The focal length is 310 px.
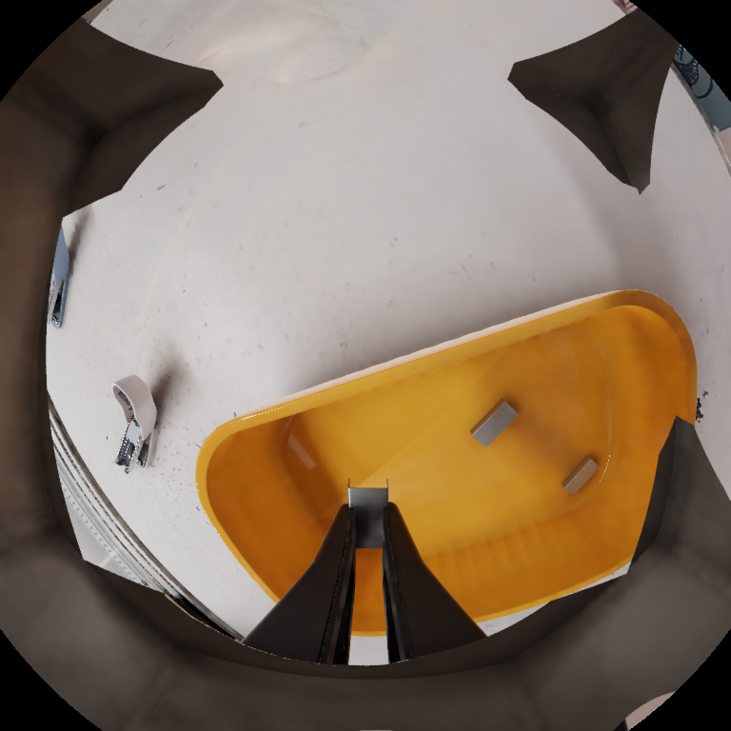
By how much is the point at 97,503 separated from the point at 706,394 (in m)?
0.635

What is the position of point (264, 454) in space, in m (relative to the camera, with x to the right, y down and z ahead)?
(-0.062, 0.054, 0.178)

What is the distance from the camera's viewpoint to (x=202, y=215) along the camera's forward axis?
6.24 inches

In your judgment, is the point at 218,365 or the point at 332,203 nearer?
the point at 332,203

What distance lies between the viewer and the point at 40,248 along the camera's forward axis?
0.030ft

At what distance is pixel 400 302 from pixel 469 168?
0.274 feet

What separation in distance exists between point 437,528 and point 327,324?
0.501 ft

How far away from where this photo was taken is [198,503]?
0.716ft

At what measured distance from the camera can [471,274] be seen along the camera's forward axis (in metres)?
0.150

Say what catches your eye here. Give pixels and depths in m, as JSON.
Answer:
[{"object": "white stapler", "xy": [137, 407], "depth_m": 0.156}]

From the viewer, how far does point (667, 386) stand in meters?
0.101

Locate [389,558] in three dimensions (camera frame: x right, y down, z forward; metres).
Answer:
(0.006, 0.047, 0.066)

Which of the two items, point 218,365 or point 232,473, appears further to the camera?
point 218,365

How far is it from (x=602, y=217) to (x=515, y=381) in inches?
4.45

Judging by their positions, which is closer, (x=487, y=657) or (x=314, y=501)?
(x=487, y=657)

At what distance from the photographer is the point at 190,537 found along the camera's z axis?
23.4 centimetres

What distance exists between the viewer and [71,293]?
0.615 feet

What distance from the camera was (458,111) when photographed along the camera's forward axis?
0.126m
